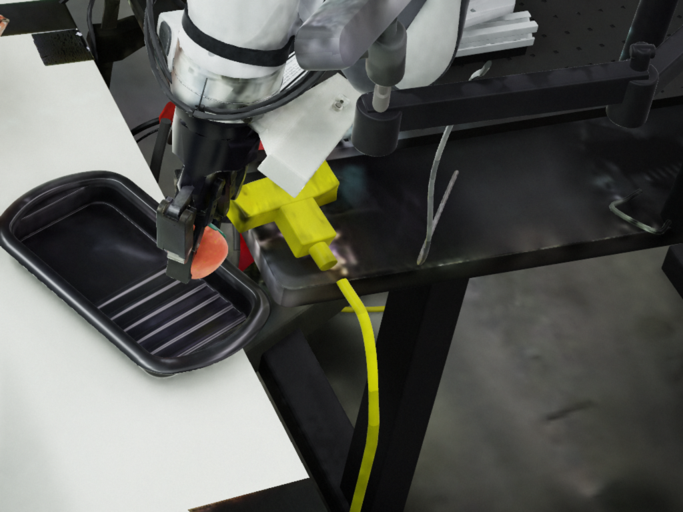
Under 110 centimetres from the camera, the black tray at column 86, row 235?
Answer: no
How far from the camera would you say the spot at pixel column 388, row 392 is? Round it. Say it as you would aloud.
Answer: two hundred seventy-seven centimetres
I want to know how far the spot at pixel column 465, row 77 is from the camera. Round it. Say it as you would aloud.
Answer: two hundred thirty-two centimetres
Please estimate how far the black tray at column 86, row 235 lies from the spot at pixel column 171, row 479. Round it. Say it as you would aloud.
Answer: twenty-nine centimetres
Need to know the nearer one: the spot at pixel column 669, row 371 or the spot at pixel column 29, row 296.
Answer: the spot at pixel column 29, row 296
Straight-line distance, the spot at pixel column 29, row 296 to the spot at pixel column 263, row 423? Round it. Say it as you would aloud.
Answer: twenty-four centimetres
